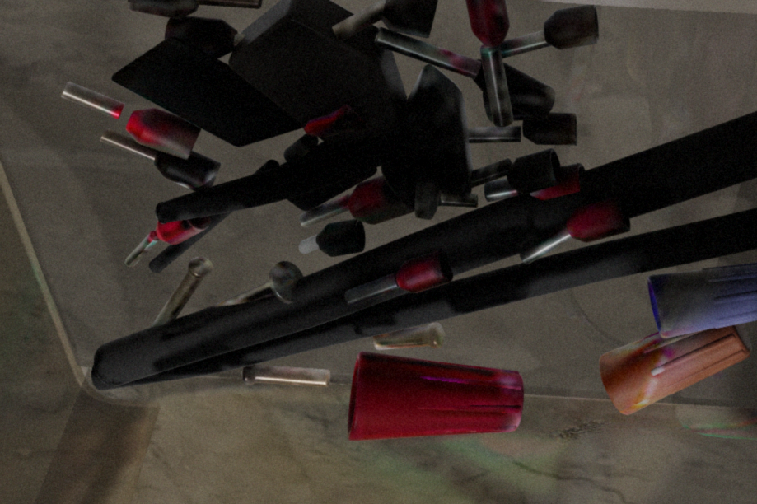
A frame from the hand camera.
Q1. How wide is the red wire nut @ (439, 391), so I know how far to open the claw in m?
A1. 0.011 m

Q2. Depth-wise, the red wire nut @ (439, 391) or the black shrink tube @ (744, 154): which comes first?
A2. the black shrink tube

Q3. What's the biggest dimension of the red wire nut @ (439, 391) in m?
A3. 0.027 m

